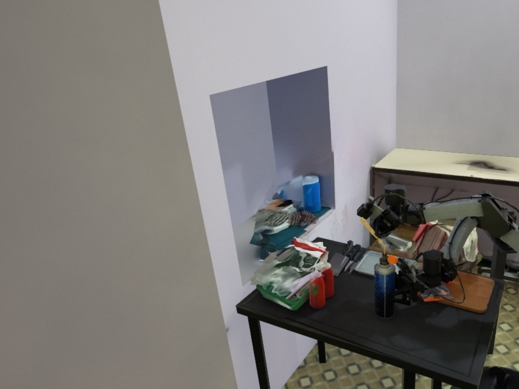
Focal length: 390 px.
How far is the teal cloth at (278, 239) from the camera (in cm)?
179.1
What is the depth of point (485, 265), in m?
2.573
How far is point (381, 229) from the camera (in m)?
1.284
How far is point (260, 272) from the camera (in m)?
1.491
